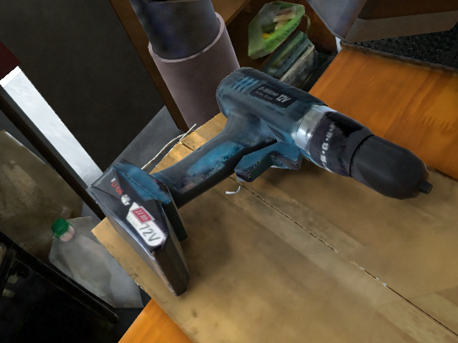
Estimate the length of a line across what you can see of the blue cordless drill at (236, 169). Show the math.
Physical span ≈ 22.0 cm
Endpoints: (109, 222), (357, 121)
Span in the image = √((357 - 109)² + (222 - 121)²) = 268 px
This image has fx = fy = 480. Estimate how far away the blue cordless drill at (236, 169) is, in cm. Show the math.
Distance = focal length × physical span / span in the image = 480 × 22.0 / 268 = 39.4 cm
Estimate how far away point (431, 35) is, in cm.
53.2
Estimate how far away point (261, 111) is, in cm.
44.1
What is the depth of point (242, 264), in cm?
41.1
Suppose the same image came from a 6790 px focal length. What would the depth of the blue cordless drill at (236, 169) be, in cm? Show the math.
Distance = focal length × physical span / span in the image = 6790 × 22.0 / 268 = 557.4 cm
